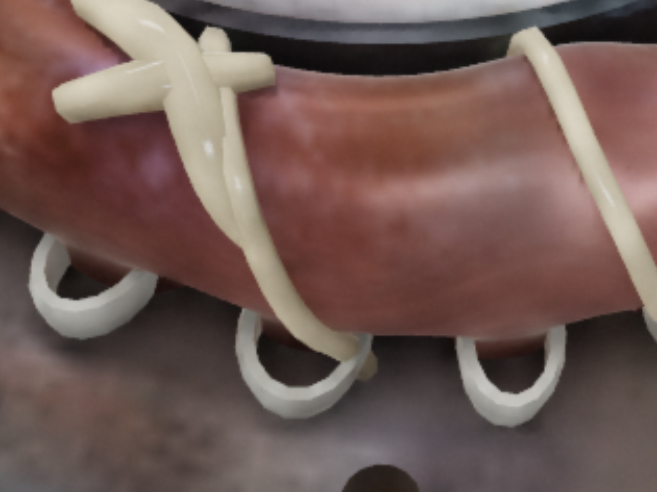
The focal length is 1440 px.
Could you estimate how far the spot at pixel (480, 384) is from the camera? Answer in a sentence.
It's 9.0 cm away.
In this image, is the spot at pixel (32, 7) over 4 cm away from the camera? Answer yes or no.
Yes
In three-dimensional space, how far apart are the spot at pixel (195, 332) and the spot at pixel (278, 46)? Tell me briefly.
2.0 cm
Range to the spot at pixel (217, 332)? Tell me briefly.
About 9.7 cm from the camera.
